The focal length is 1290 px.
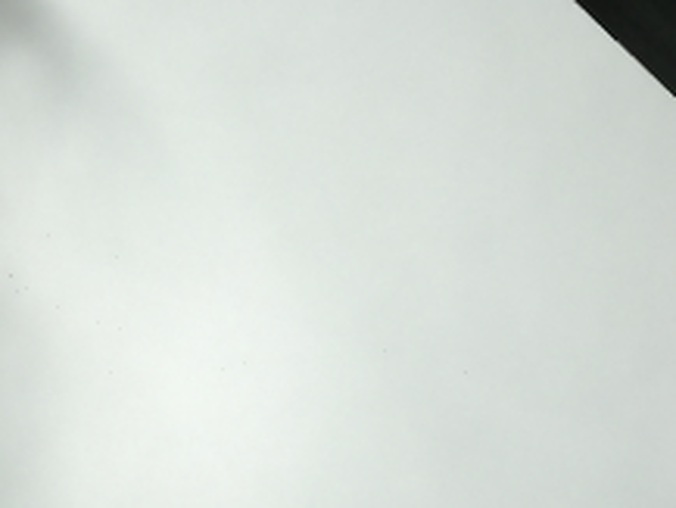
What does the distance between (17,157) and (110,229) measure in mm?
22

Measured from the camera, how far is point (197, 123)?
0.25 m

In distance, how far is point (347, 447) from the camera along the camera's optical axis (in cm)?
24.8

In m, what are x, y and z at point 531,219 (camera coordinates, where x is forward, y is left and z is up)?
(0.277, -0.040, 0.007)

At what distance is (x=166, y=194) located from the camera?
0.24 metres

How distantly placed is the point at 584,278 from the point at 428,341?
40 millimetres

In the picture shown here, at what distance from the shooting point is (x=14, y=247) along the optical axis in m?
0.23

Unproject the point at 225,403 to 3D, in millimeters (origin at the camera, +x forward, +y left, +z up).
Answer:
(240, 21, -28)

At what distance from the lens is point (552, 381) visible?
27.0 cm

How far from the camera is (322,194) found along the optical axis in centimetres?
25.9

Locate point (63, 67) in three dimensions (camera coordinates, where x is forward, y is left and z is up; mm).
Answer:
(243, 52, 36)

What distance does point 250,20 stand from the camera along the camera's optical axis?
10.30 inches

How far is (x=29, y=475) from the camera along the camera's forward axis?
0.22 m

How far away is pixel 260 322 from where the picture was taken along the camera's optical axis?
247mm

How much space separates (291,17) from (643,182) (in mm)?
86
